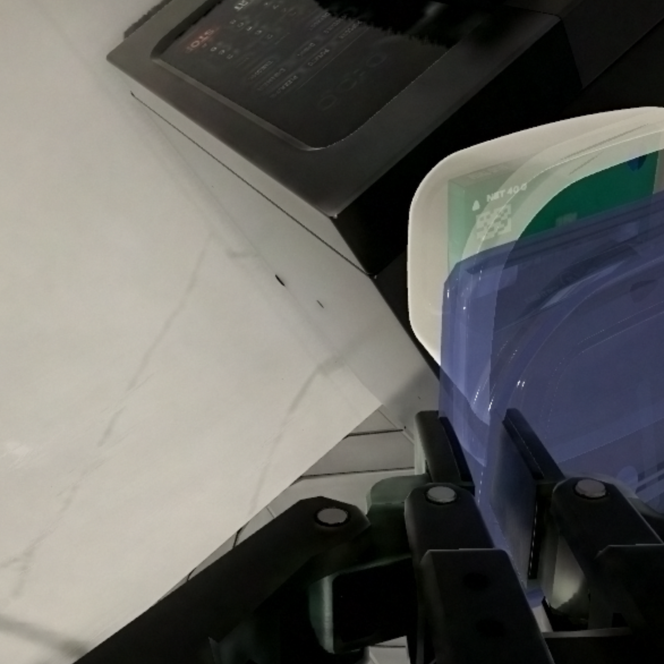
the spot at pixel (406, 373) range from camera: 378mm
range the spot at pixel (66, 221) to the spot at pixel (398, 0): 306mm
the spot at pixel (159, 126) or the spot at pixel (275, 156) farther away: the spot at pixel (159, 126)
